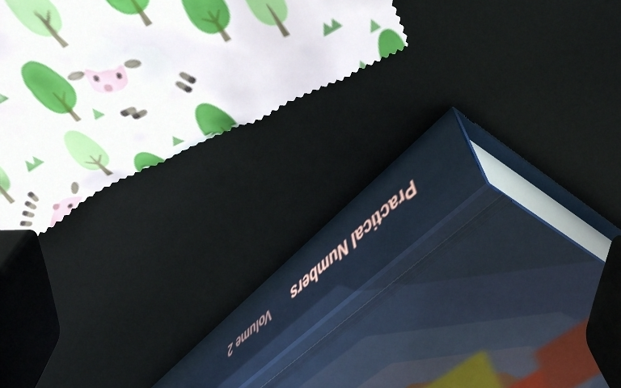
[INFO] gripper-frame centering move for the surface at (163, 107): 5.0cm left, 1.4cm down
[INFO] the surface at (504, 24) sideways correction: 5.9cm right
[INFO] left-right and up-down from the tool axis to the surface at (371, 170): 2.1cm right, 4.5cm down
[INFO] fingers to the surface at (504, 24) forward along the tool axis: 10.6cm
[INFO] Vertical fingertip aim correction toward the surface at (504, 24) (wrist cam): up
